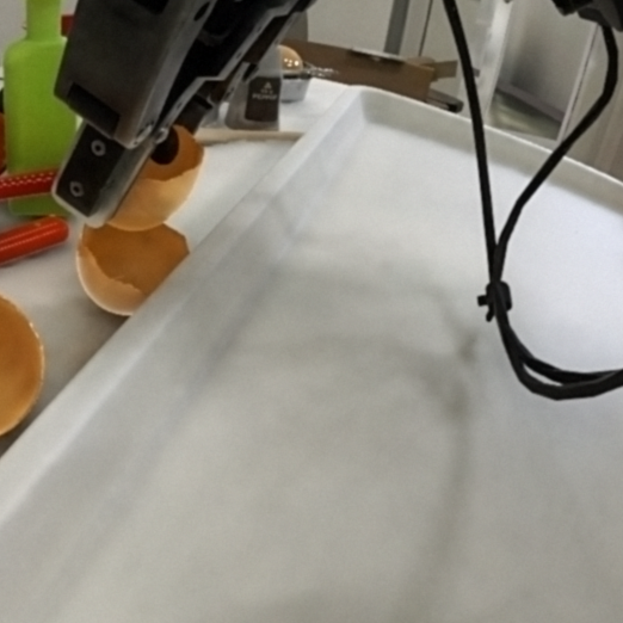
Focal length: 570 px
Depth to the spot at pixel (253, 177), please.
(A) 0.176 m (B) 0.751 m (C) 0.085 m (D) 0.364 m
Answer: D
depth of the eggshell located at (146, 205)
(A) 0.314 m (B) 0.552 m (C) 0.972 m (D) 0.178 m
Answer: D
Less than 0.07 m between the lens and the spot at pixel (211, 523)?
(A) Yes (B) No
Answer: B
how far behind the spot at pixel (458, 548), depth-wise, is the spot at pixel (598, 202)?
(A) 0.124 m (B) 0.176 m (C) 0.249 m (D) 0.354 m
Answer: D
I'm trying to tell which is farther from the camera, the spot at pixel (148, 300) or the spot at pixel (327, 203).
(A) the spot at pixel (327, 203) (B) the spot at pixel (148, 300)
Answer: A
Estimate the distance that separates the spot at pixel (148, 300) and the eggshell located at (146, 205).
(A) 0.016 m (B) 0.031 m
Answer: B
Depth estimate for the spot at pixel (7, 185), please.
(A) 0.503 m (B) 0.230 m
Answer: B
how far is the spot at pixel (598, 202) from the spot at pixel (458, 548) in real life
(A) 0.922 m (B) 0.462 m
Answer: B
